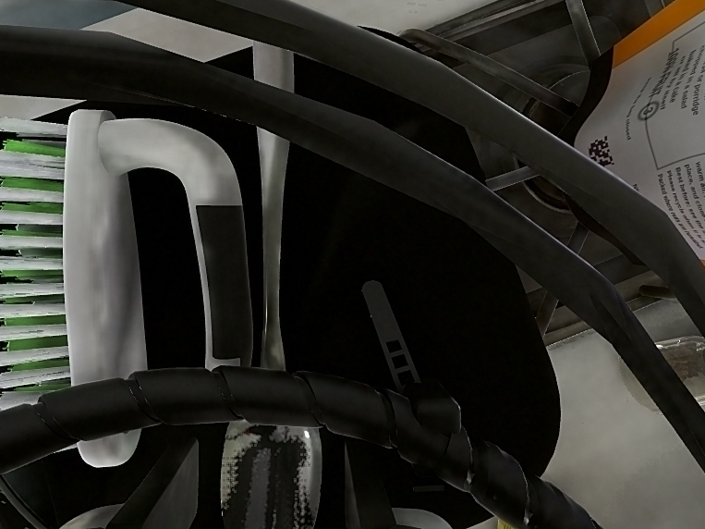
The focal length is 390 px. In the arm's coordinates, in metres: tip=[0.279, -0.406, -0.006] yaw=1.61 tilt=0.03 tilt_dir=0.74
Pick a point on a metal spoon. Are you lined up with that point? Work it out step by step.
Metal spoon: at (281, 489)
Spot straight below the gripper: (279, 430)
Error right in the image ~ 0.001 m
Error up in the image ~ -0.017 m
Image right, in the arm's axes = (cos(yaw), sin(yaw)) = (cos(1.61), sin(1.61)) = (-0.039, 0.999)
Image up, in the arm's axes = (-sin(yaw), cos(yaw)) = (-0.999, -0.039)
Move = error right * image right + error up * image up = 0.001 * (-0.039, 0.999) + (-0.017) * (-0.999, -0.039) = (0.017, 0.002) m
Goal = tip + move = (0.279, -0.406) + (0.017, 0.002) = (0.296, -0.404) m
Length of the move = sqrt(0.017**2 + 0.002**2) = 0.017 m
Lined up (within 0.02 m)? 0.017 < 0.02, so yes
